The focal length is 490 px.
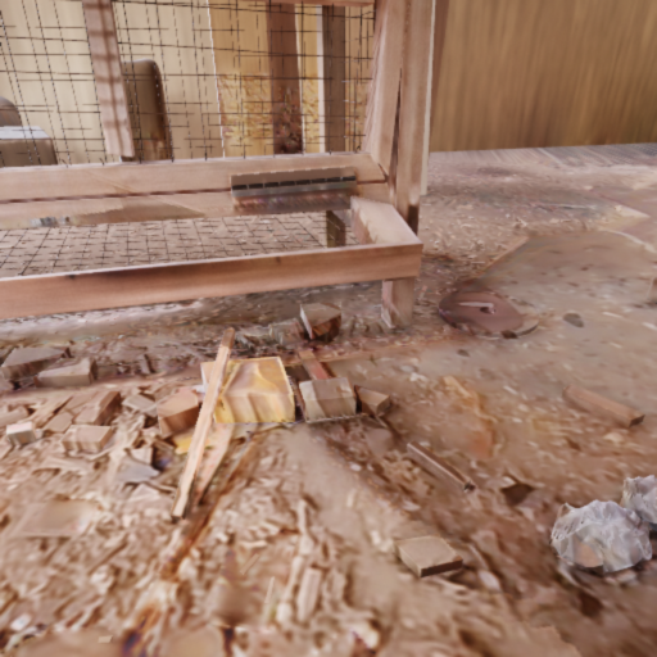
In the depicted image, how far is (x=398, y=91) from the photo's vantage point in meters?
0.383

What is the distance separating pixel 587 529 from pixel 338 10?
52.8 centimetres

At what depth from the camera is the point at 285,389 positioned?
34.6 cm

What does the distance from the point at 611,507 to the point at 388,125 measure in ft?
1.004

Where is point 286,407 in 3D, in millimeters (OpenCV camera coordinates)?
(-29, 56, 345)

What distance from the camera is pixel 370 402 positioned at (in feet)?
1.167

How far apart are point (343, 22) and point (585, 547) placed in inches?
20.86

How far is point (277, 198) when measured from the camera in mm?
392

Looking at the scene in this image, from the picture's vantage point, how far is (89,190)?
1.165 feet

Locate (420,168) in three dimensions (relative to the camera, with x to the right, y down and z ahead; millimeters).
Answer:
(77, -135, 411)

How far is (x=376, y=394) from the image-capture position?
36.4 centimetres

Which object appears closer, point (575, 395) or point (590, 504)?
point (590, 504)

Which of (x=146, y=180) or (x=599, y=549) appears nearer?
(x=599, y=549)

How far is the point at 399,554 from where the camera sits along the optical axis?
0.829ft

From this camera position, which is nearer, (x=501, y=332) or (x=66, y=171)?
(x=66, y=171)

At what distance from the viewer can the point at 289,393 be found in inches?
13.46

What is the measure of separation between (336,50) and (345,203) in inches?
9.22
